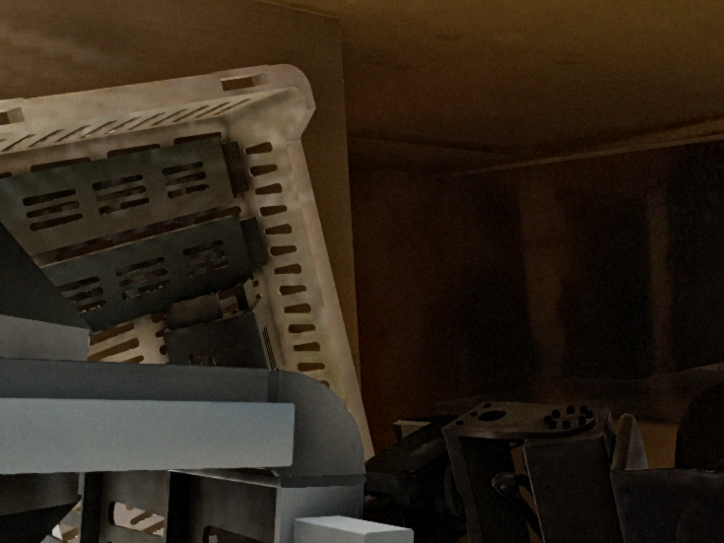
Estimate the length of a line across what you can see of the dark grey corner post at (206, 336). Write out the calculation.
Real size ≈ 8.3 cm
Edge pixels: (165, 347), (267, 322)
Size in pixels = √((267 - 165)² + (347 - 322)²) = 105 px
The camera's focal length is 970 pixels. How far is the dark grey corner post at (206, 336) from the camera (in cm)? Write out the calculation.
Distance = focal length × real size / size in pixels = 970 × 8.3 / 105 = 76.7 cm
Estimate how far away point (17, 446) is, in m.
0.10
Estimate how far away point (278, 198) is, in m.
0.77
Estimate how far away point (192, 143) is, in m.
0.73
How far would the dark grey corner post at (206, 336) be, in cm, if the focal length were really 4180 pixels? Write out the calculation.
Distance = focal length × real size / size in pixels = 4180 × 8.3 / 105 = 330.4 cm
